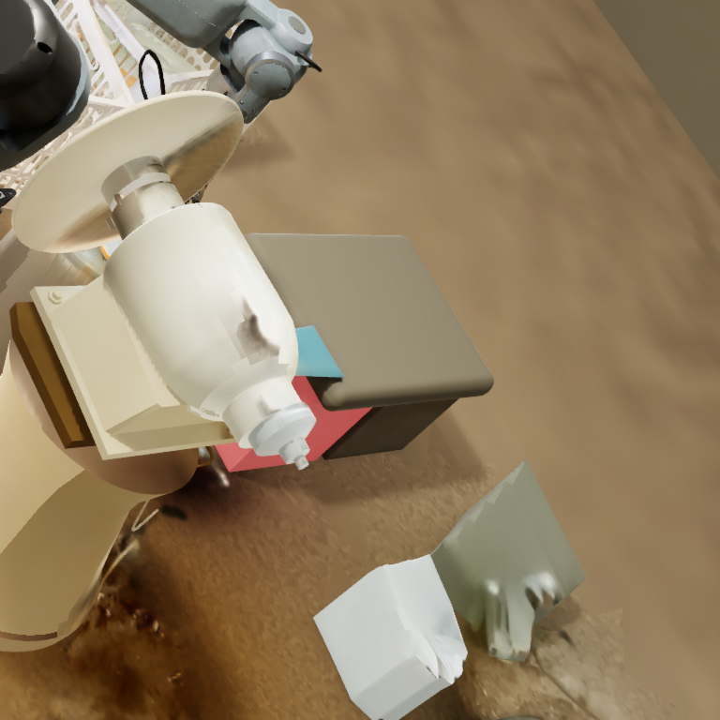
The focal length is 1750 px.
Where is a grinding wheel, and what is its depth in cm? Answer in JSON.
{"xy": [95, 171], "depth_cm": 183.1}
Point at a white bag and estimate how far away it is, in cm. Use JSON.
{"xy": [378, 639], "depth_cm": 230.5}
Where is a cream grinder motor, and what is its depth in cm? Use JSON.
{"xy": [229, 350], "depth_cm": 174.9}
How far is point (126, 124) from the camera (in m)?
1.78
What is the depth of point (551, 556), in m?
2.67
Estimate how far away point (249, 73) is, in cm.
200.3
